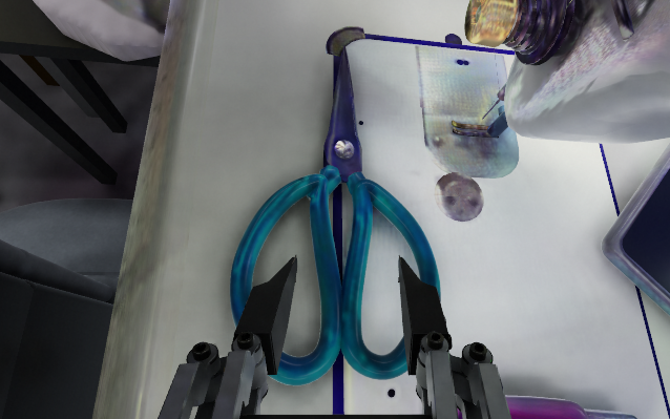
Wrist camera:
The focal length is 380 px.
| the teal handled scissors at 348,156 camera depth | 22.0 centimeters. |
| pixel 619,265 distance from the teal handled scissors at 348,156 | 17.8 centimeters. |
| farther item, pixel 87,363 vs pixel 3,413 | Pixel 87,363. |
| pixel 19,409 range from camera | 33.6 centimeters. |
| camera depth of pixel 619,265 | 22.4 centimeters. |
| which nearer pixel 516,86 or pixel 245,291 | Pixel 516,86. |
